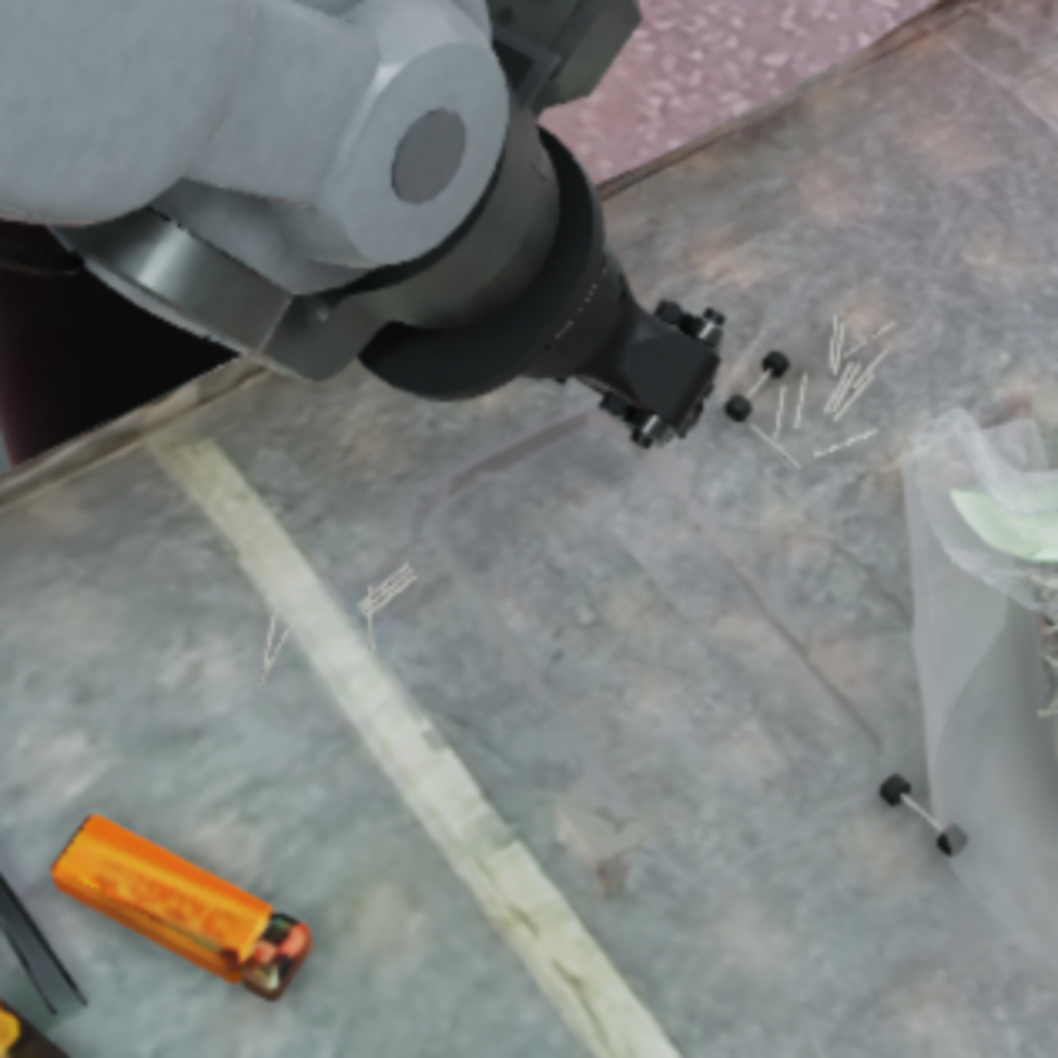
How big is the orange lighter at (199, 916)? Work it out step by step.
Actual size ≈ 8.2 cm
Opposite edges: (66, 847), (297, 968)
Size in pixels = √((297 − 66)² + (968 − 847)²) = 261 px
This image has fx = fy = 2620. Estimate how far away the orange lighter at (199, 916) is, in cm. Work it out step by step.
Depth = focal length × actual size / size in pixels = 2620 × 8.2 / 261 = 82.3 cm
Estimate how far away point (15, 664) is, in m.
0.864
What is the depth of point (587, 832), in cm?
80.2
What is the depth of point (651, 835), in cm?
79.9
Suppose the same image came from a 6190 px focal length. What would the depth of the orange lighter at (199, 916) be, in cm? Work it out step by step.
Depth = focal length × actual size / size in pixels = 6190 × 8.2 / 261 = 194.5 cm
